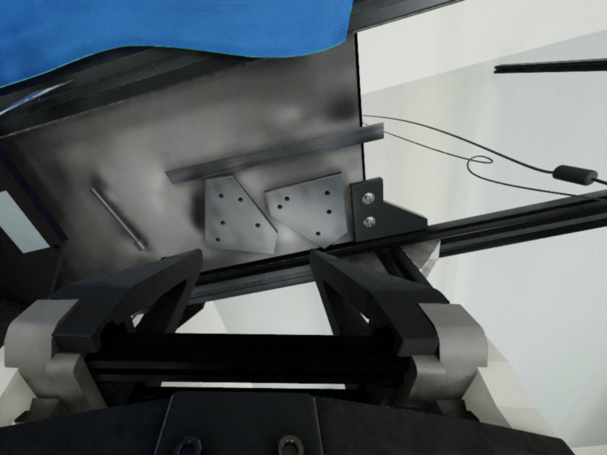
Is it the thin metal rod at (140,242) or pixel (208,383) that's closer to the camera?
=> It looks like the thin metal rod at (140,242) is nearer.
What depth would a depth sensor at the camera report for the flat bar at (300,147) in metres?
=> Somewhere near 0.189m.
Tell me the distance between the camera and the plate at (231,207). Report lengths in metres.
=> I'd say 0.201m.
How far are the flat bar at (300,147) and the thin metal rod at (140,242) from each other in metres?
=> It comes to 0.151m.
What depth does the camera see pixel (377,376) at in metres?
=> 0.085m or so.
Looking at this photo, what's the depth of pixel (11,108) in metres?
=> Its depth is about 0.111m.
